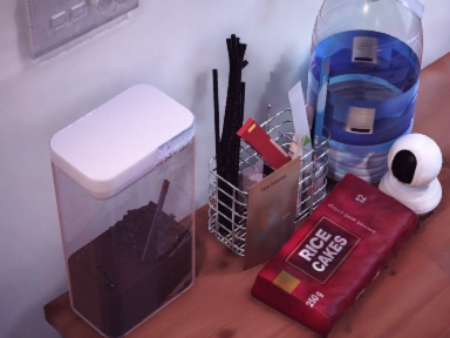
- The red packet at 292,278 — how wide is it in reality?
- 0.12 metres
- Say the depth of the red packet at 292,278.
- 1.67 metres
